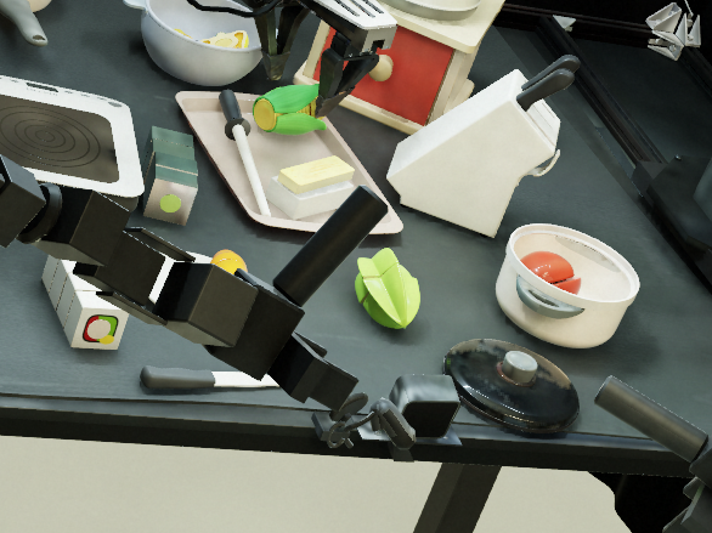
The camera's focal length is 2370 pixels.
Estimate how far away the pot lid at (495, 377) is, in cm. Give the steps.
Physical span ≈ 11.4 cm
Opposite edges: (446, 353), (576, 418)
Span in pixels = √((576 - 446)² + (418 - 353)²) = 145 px
Depth = focal length × physical span / span in pixels = 2370 × 11.4 / 145 = 186.3 cm
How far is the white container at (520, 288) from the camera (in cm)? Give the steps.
Physical span ≈ 10.8 cm
Opposite edges: (504, 260), (624, 314)
Span in pixels = √((624 - 504)² + (314 - 260)²) = 132 px
Depth = focal length × physical span / span in pixels = 2370 × 10.8 / 132 = 193.9 cm
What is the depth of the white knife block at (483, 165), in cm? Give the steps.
Physical span ≈ 14.8 cm
Opposite edges: (416, 209), (558, 118)
Span in pixels = √((558 - 416)² + (209 - 118)²) = 169 px
Depth = focal length × physical span / span in pixels = 2370 × 14.8 / 169 = 207.6 cm
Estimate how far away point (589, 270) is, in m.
2.030
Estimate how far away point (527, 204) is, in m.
2.169
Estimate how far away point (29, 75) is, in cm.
207.9
